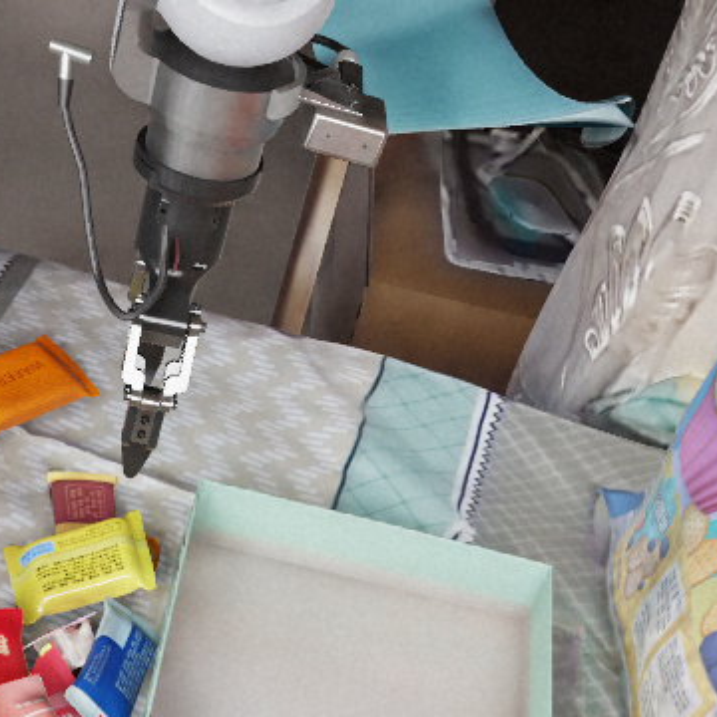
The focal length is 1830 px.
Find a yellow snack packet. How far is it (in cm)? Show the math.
Position in the image: (48, 584)
Endpoints: (12, 587), (146, 549)
Span in the image = sqrt((146 - 12)^2 + (587 - 549)^2) = 139 px
Real span: about 8.3 cm
Distance from the camera = focal length * real span / span in the image = 1830 * 8.3 / 139 = 109.3 cm
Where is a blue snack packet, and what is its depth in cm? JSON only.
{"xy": [132, 656], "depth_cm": 104.3}
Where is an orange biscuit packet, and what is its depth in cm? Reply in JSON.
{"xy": [46, 389], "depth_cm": 120.1}
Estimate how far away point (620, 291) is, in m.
1.344
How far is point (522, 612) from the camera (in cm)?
114.2
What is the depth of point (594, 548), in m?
1.221
